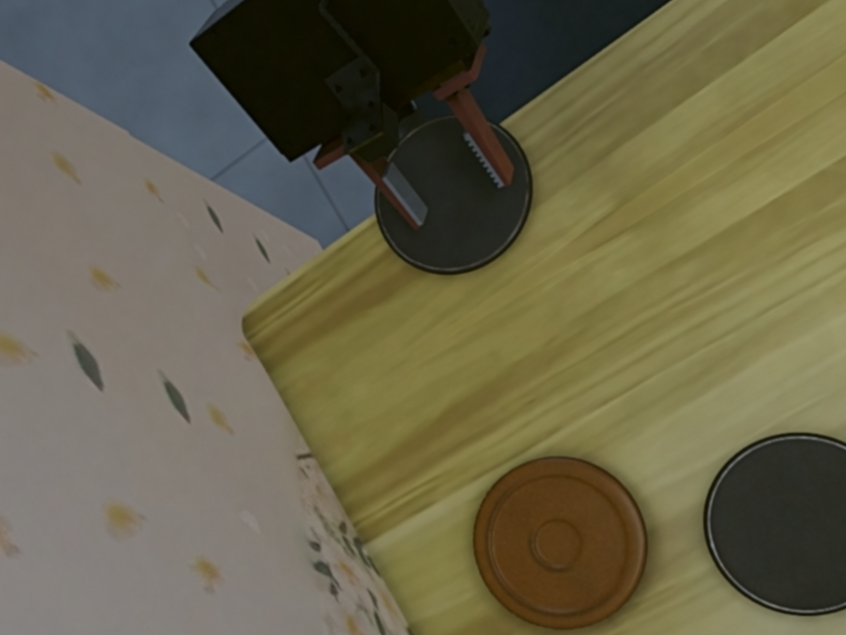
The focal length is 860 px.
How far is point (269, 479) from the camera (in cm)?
53.1
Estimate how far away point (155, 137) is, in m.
1.513
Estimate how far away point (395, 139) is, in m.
0.471
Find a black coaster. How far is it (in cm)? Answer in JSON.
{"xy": [785, 525], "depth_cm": 52.4}
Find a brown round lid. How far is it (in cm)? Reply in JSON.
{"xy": [584, 569], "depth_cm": 55.1}
